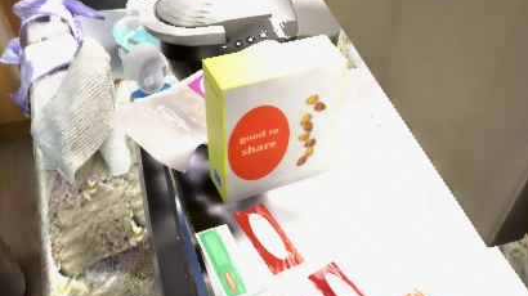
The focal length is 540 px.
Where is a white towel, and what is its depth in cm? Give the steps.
Pixel: (65, 152)
Edges: (32, 122), (120, 102)
Apparent size = sqrt((120 - 32)^2 + (122 - 102)^2) = 90 px
Physical size ≈ 16.1 cm
Distance = focal length * physical size / apparent size = 540 * 16.1 / 90 = 96.6 cm
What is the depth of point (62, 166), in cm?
92.8
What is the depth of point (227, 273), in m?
0.54
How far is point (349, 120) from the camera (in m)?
0.71
